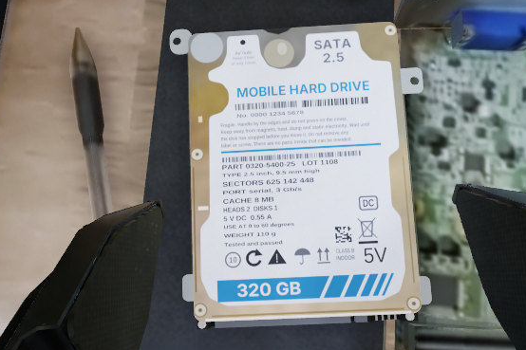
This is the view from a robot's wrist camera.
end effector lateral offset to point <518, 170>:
9.0 cm to the right.
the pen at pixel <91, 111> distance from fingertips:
10.6 cm.
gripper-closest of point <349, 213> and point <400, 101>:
Point <349, 213>.
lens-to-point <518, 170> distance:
15.5 cm.
